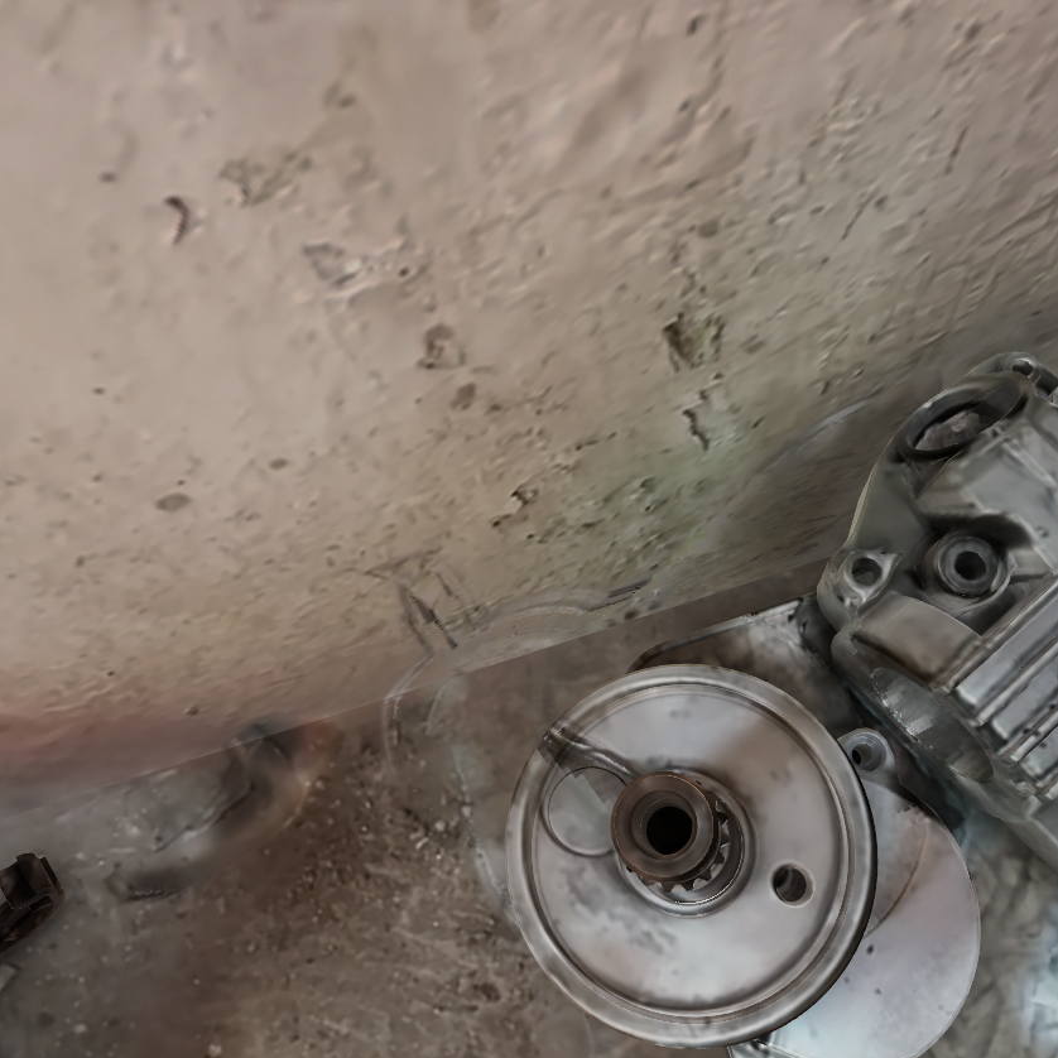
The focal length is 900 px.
[request] Find the distance between the silver disc @ 667,933 and the camera. In centimetres, please.
[reply] 23
[request] Width of the silver disc @ 667,933 please. In centimetres, please.
[reply] 10
